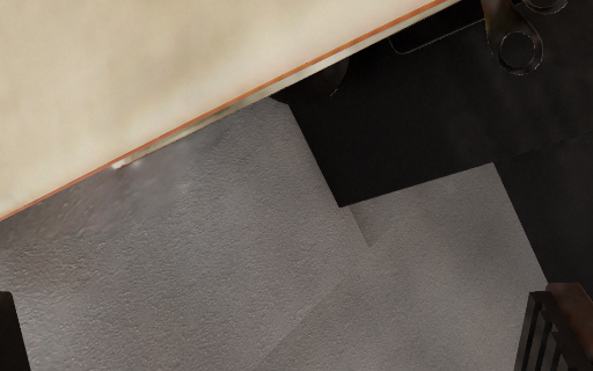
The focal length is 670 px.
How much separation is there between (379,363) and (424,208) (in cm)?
33.2

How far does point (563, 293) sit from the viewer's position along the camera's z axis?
0.301 ft

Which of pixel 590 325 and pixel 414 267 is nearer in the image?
pixel 590 325

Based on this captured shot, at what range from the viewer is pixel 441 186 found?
1.316m

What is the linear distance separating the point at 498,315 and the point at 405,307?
317 mm

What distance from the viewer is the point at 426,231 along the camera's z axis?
1.237 meters

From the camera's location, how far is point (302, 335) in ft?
3.086

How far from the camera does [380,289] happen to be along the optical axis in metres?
1.094

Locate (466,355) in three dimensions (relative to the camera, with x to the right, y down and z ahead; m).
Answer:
(0.312, 0.312, 1.227)

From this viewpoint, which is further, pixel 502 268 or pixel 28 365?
pixel 502 268

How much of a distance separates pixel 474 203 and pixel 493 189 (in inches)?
4.20

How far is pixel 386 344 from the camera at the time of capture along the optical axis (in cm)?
106.9

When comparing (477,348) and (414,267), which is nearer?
(414,267)

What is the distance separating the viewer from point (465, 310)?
126.3 cm

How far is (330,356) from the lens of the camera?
97.0 cm

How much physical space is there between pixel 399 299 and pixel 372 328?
93 mm

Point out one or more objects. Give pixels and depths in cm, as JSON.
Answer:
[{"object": "long ring spanner", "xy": [497, 28], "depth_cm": 45.1}]

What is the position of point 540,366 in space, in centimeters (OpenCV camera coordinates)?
(3.3, 2.5, 9.1)
